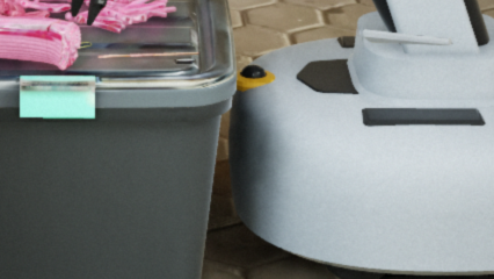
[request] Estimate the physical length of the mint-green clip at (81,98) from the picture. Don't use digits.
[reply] Ten centimetres.
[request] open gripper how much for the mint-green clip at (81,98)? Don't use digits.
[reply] Six centimetres.
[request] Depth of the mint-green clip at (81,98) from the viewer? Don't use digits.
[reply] Three hundred eighty-four centimetres.
